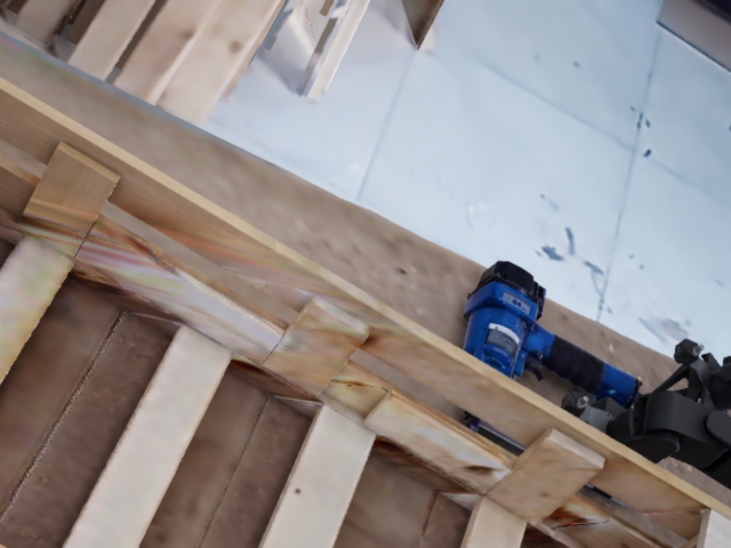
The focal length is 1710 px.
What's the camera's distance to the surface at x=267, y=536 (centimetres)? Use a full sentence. Along the camera's viewing axis, the surface at x=267, y=536 is 203 cm out.
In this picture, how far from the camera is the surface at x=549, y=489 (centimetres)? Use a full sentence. The distance between the lens and the surface at x=549, y=489 is 217 cm.
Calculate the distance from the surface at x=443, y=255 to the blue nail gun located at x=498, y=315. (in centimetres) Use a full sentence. The surface at x=443, y=255 and the blue nail gun located at x=498, y=315 sit about 17 cm from each other.
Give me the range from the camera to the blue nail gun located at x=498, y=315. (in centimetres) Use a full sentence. The camera sees the blue nail gun located at x=498, y=315 at a depth of 236 cm.
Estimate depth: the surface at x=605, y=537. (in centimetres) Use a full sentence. From the viewpoint of this photo, the surface at x=605, y=537 is 222 cm away.
